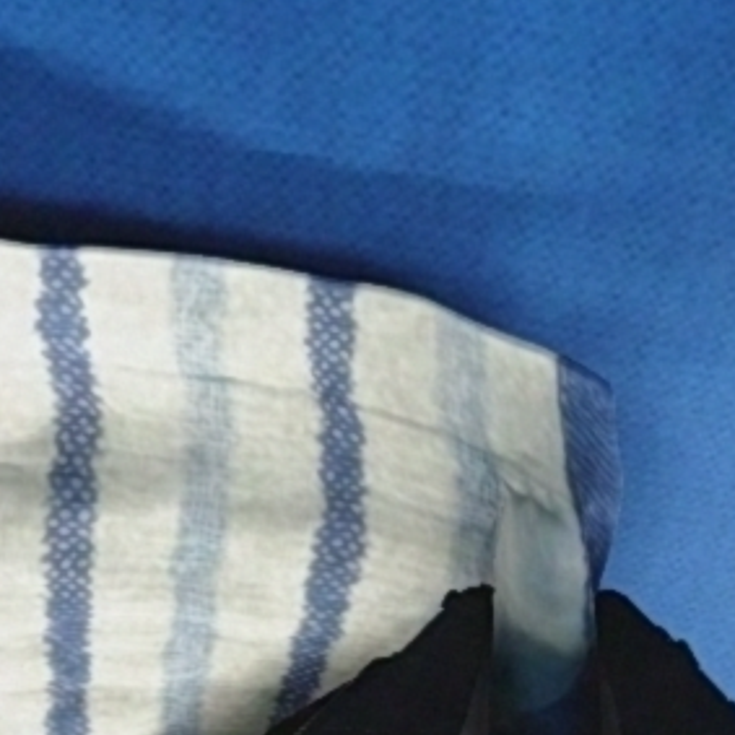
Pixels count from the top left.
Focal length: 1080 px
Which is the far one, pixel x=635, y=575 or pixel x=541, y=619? The more distant is pixel x=635, y=575.
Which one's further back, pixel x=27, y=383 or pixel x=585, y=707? Looks like pixel x=27, y=383.
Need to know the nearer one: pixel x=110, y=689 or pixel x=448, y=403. The closer one is pixel x=448, y=403.
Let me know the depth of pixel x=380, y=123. 116 mm or so.
